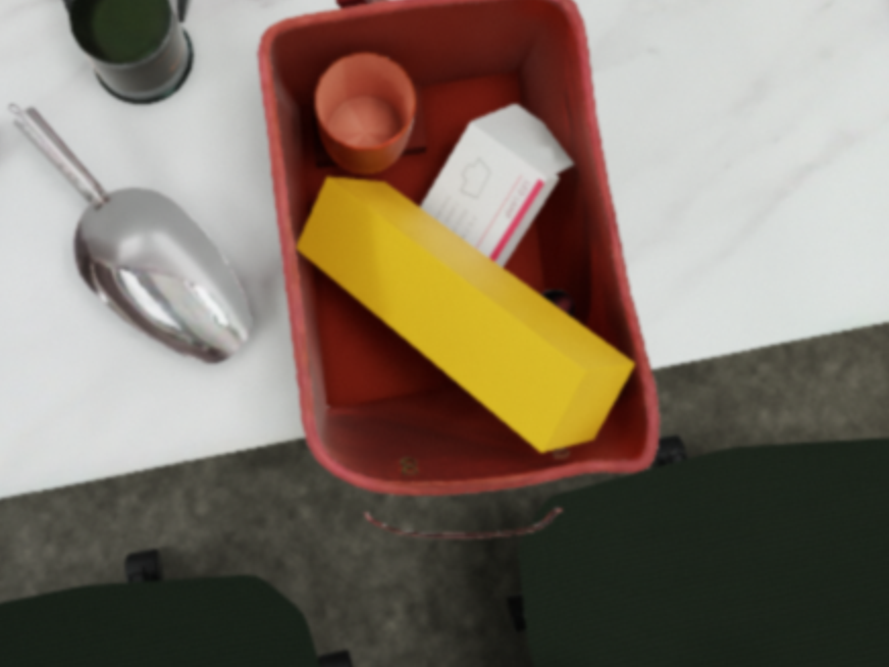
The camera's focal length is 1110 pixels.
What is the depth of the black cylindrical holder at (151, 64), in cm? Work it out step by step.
True size ≈ 7.8 cm
Edge pixels: (89, 59), (172, 14)
Size in pixels = √((172 − 89)² + (59 − 14)²) = 94 px
Distance from the camera = focal length × true size ÷ size in pixels = 1110 × 7.8 ÷ 94 = 92.1 cm
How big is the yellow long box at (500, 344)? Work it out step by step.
True size ≈ 28.6 cm
Edge pixels: (312, 208), (604, 419)
Size in pixels = √((604 − 312)² + (419 − 208)²) = 360 px
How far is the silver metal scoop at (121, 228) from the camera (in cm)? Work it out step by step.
True size ≈ 9.4 cm
Edge pixels: (77, 273), (158, 192)
Size in pixels = √((158 − 77)² + (273 − 192)²) = 115 px
Distance from the camera = focal length × true size ÷ size in pixels = 1110 × 9.4 ÷ 115 = 90.7 cm
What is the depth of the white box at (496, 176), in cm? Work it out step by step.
True size ≈ 8.6 cm
Edge pixels: (454, 147), (540, 207)
Size in pixels = √((540 − 454)² + (207 − 147)²) = 105 px
Distance from the camera = focal length × true size ÷ size in pixels = 1110 × 8.6 ÷ 105 = 90.9 cm
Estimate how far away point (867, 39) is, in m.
1.040
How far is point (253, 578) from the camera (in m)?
1.196
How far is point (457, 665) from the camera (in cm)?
157.8
